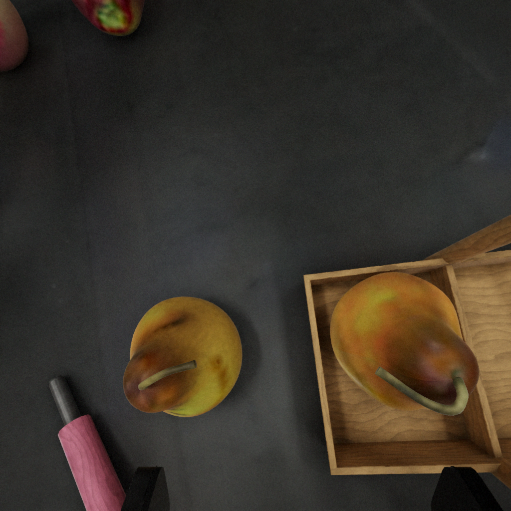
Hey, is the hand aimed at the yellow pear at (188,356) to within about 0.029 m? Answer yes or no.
no
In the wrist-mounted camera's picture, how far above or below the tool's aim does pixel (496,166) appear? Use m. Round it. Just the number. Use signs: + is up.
0.08
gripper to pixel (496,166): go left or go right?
right
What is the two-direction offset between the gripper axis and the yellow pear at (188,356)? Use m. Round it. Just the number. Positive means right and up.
[-0.05, -0.02]
